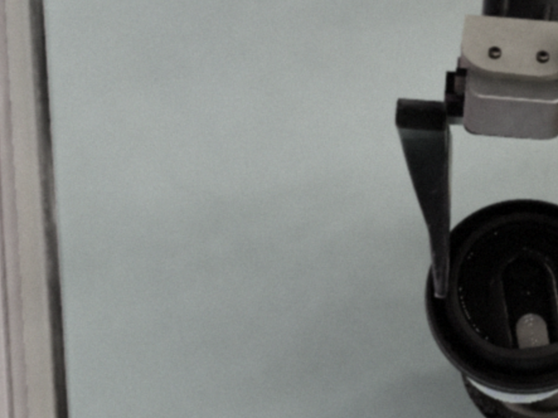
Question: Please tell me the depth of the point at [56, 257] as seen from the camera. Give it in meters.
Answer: 2.02 m

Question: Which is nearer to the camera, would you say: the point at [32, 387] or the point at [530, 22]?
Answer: the point at [530, 22]

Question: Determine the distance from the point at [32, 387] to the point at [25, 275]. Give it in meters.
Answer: 0.06 m

